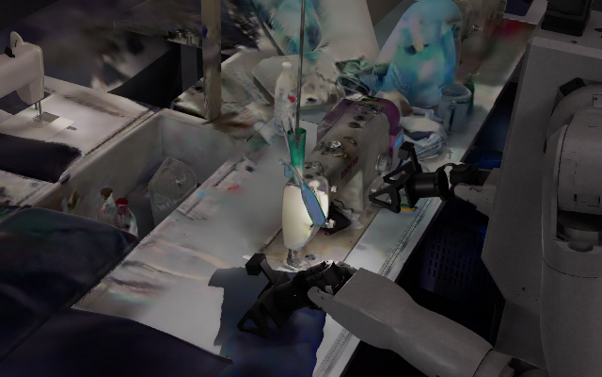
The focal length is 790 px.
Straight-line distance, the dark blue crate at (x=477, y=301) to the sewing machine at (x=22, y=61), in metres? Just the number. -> 1.44
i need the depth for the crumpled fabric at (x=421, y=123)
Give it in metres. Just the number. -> 2.25
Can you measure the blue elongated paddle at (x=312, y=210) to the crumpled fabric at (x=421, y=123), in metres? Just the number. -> 0.79
